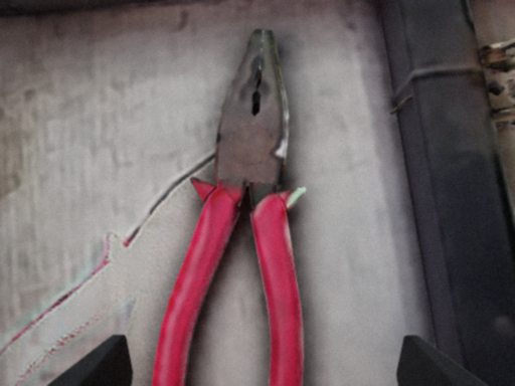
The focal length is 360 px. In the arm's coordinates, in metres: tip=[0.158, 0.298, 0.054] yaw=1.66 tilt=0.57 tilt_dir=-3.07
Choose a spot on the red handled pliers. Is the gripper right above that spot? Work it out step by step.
Red handled pliers: pixel (242, 154)
Going straight down, the gripper lands at: (259, 313)
Gap right in the image ~ -0.007 m
Gap up in the image ~ 0.062 m
Image right, in the arm's axes = (cos(yaw), sin(yaw)) = (cos(1.66), sin(1.66)) = (-0.089, 0.996)
Image up, in the arm's axes = (-sin(yaw), cos(yaw)) = (-0.996, -0.089)
Move = gap right * image right + gap up * image up = -0.007 * (-0.089, 0.996) + 0.062 * (-0.996, -0.089) = (-0.061, -0.012) m
New position = tip + move = (0.158, 0.298) + (-0.061, -0.012) = (0.097, 0.286) m
Length of the move = sqrt((-0.061)**2 + (-0.012)**2) = 0.062 m
Lined up (within 0.02 m)? 0.062 >= 0.02, so no
